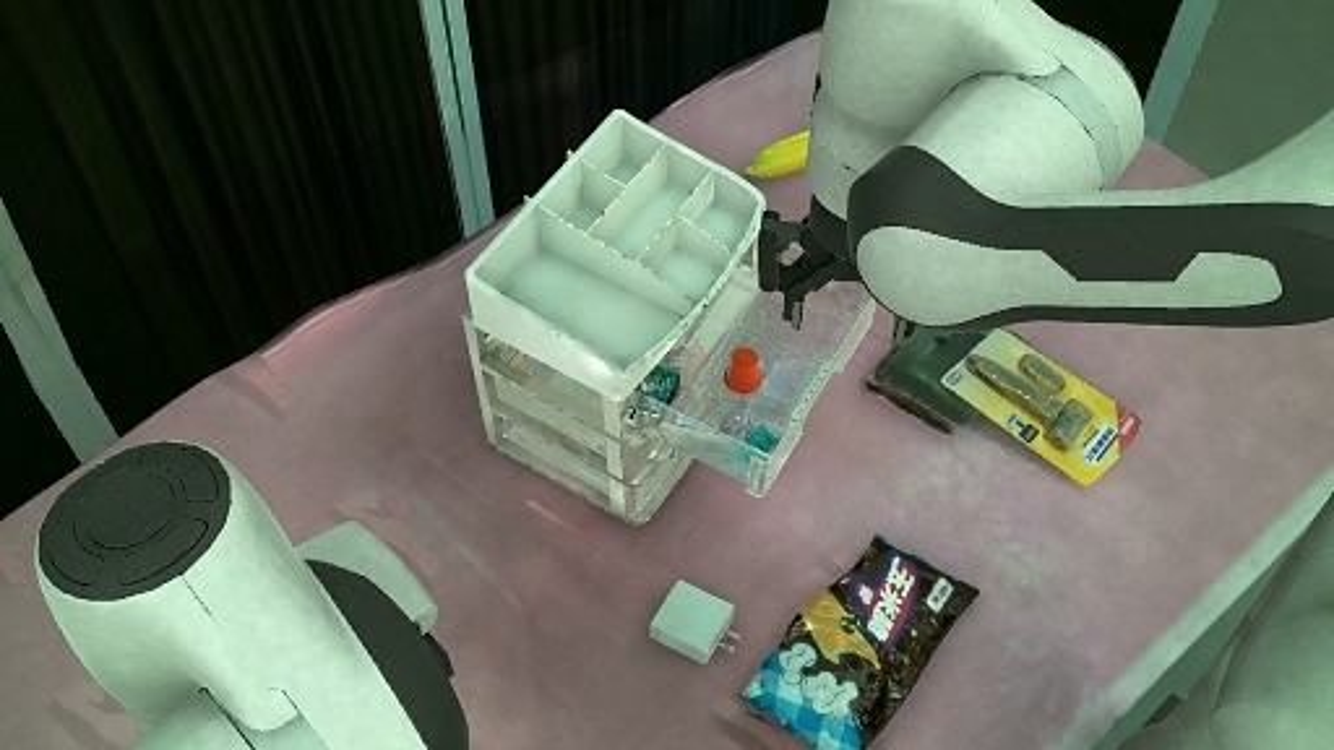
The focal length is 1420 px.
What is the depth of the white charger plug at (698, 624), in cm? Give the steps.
Physical size ≈ 5.1 cm
Edges: (684, 653), (713, 596)
Apparent size = sqrt((713 - 684)^2 + (653 - 596)^2) = 64 px
Distance from the camera = focal length * physical size / apparent size = 1420 * 5.1 / 64 = 113.2 cm
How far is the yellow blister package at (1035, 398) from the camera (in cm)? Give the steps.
Physical size ≈ 16.1 cm
Edges: (970, 351), (1119, 458)
Apparent size = sqrt((1119 - 970)^2 + (458 - 351)^2) = 183 px
Distance from the camera = focal length * physical size / apparent size = 1420 * 16.1 / 183 = 124.9 cm
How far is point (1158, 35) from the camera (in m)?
1.877
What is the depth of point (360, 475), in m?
1.249
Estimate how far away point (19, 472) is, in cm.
168.1
